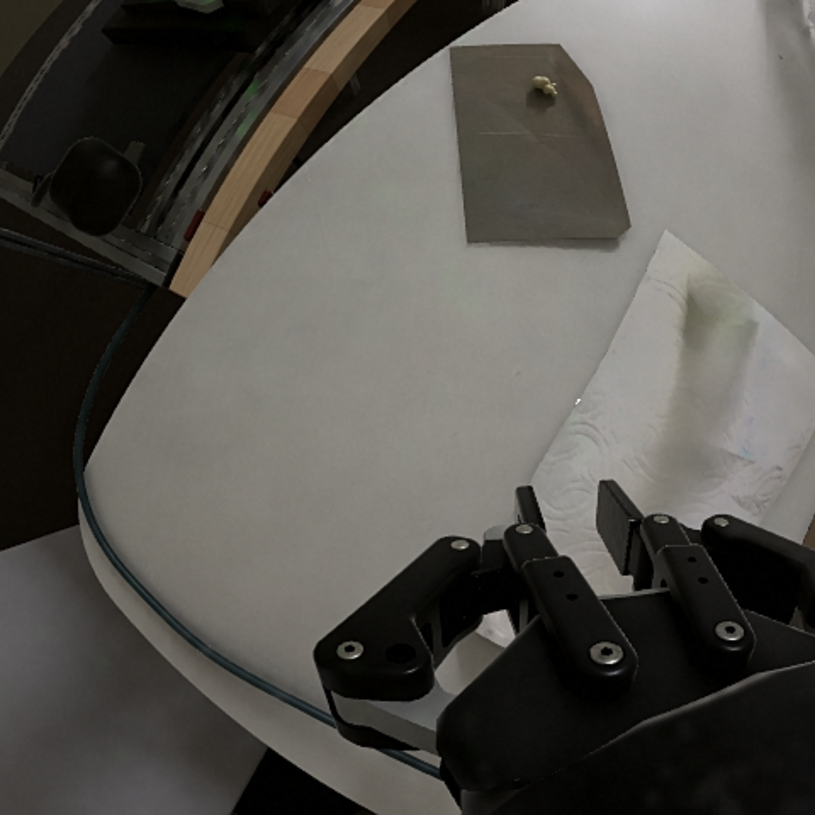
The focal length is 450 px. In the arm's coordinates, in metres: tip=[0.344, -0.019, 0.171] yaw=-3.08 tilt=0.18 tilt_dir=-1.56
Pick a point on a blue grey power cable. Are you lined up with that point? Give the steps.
Blue grey power cable: pixel (197, 642)
Spot straight below the gripper: (532, 467)
Error right in the picture ≈ -0.241 m
Error up in the picture ≈ -0.131 m
Picture right, in the arm's axes = (cos(yaw), sin(yaw)) = (cos(-3.08), sin(-3.08)) = (-0.998, -0.062)
Picture up, in the arm's axes = (-sin(yaw), cos(yaw)) = (0.062, -0.998)
Move = error right × picture right + error up × picture up = -0.241 × (-0.998, -0.062) + (-0.131) × (0.062, -0.998) = (0.232, 0.146) m
Target = tip + move = (0.344, -0.019) + (0.232, 0.146) = (0.576, 0.127) m
Distance to move = √(0.232² + 0.146²) = 0.274 m
Lined up (within 0.02 m)? 0.274 ≥ 0.02, so no
